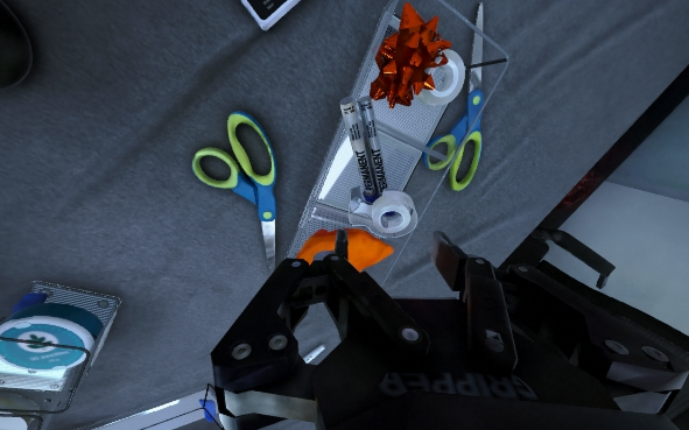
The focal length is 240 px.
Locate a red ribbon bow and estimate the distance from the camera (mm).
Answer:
[415, 39], 182 mm

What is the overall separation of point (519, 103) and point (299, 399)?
0.399 metres

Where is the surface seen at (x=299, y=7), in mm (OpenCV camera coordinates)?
(-42, -192, 214)

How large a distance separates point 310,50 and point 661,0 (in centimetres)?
45.5

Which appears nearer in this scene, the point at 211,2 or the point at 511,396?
the point at 511,396

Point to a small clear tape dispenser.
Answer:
[382,224]

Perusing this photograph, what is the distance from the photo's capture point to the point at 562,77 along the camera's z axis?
11.84 inches

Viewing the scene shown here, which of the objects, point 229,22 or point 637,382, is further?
point 229,22

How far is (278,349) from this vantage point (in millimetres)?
70

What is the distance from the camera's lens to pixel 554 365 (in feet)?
0.234

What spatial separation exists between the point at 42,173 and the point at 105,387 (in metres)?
0.312

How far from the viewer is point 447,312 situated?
0.294 feet

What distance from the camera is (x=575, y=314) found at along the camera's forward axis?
0.293 feet

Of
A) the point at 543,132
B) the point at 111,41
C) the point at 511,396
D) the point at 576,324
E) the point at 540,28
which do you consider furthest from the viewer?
the point at 543,132

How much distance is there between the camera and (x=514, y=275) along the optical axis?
11.3 centimetres

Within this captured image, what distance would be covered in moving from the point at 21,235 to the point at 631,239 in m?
1.952

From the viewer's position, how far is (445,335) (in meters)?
0.079

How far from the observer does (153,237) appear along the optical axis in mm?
279

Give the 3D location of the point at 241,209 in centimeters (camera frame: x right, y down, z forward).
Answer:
(-12.2, -0.8, 28.6)
